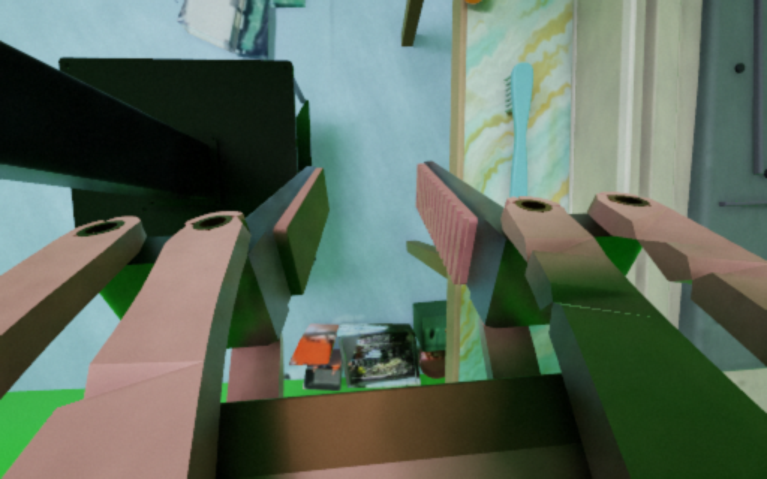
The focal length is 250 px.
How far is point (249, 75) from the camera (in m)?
0.635
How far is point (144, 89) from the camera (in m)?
0.622
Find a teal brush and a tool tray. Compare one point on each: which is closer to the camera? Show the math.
Teal brush: at (519, 172), depth ≈ 19.5 cm
Tool tray: at (372, 355), depth ≈ 91.8 cm
Compare the depths: 19.5 < 91.8
Closer: teal brush
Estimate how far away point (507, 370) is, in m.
0.046
